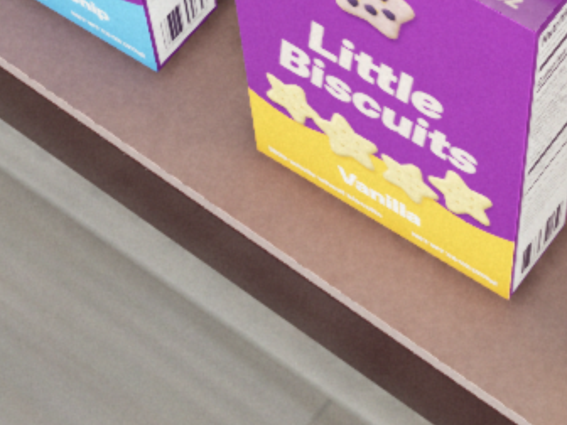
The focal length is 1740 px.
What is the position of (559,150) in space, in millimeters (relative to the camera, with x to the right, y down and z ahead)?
(107, -24, 670)

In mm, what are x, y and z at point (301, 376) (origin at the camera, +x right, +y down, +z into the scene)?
(8, 77, 816)

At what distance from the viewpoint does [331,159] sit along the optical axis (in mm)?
733

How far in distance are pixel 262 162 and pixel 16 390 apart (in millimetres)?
166

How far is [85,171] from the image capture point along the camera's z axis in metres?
0.847

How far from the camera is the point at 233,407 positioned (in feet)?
2.660

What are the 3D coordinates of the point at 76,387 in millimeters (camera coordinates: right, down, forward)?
(-97, 82, 822)

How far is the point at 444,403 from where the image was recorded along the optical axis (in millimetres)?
749

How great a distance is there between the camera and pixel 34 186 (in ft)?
2.887

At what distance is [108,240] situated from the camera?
0.861 metres

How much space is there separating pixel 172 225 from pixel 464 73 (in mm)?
243

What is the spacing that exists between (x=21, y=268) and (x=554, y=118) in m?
0.321

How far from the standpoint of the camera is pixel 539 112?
2.025 ft

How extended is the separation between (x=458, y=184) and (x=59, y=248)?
0.257 metres

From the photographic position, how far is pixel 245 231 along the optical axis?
76.0cm

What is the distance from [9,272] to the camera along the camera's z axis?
85.6cm
